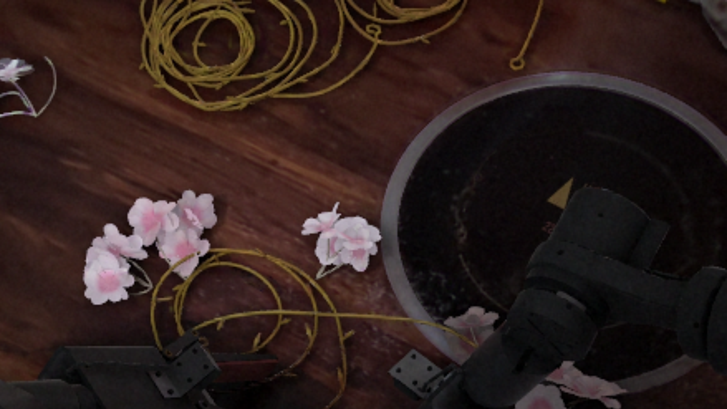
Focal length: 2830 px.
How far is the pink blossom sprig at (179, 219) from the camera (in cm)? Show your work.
True size ≈ 5.9 cm
Endpoints: (155, 246), (203, 193)
Size in the image = √((203 − 155)² + (246 − 193)²) = 72 px
Depth = focal length × true size / size in the image = 2830 × 5.9 / 72 = 231.9 cm
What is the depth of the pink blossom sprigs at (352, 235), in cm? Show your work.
True size ≈ 5.1 cm
Endpoints: (318, 245), (377, 229)
Size in the image = √((377 − 318)² + (245 − 229)²) = 61 px
Depth = focal length × true size / size in the image = 2830 × 5.1 / 61 = 236.6 cm
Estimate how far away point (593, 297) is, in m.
1.827
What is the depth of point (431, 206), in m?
2.336
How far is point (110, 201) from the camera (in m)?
2.358
